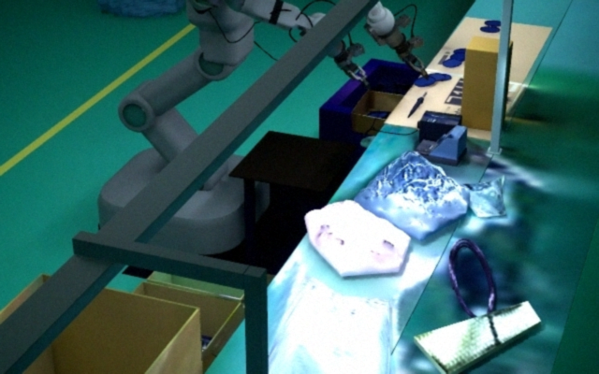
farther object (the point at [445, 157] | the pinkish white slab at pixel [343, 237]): The point at [445, 157]
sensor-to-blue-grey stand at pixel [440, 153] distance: 3.64 m
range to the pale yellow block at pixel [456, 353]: 2.74 m
